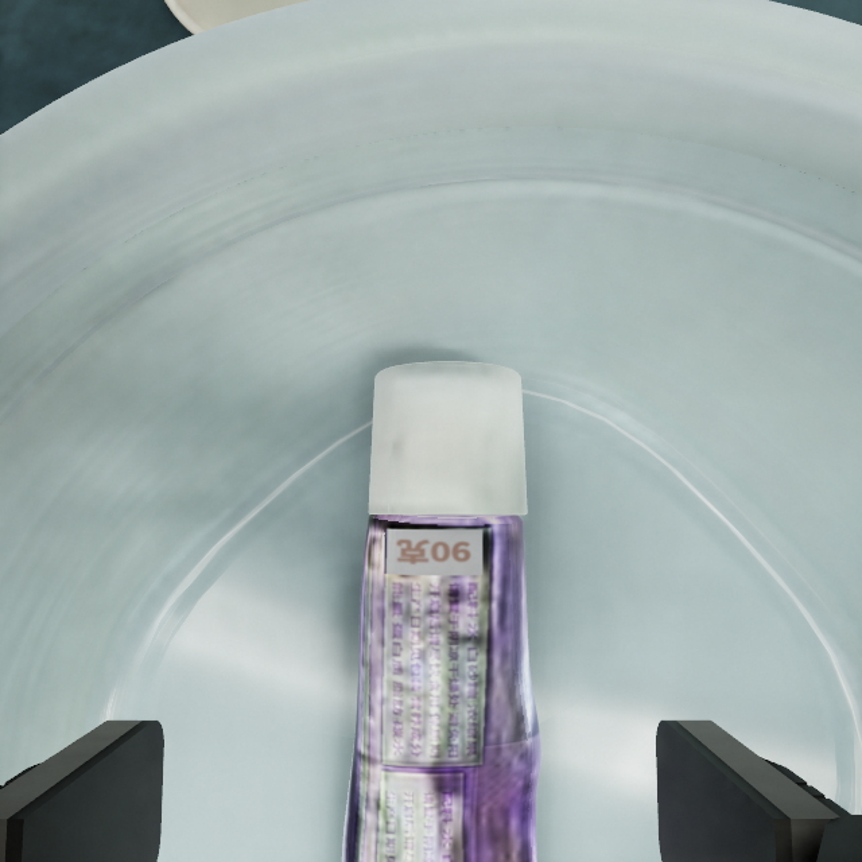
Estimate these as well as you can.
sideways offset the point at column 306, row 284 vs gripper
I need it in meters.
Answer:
Left 0.021 meters
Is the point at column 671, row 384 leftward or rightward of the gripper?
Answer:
Right
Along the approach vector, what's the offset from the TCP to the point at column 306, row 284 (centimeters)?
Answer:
2.5 centimeters
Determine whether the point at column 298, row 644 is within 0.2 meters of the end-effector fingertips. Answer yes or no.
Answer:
Yes
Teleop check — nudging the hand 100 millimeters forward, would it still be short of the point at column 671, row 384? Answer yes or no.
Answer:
No
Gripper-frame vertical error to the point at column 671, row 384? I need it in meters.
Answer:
Up 0.069 meters
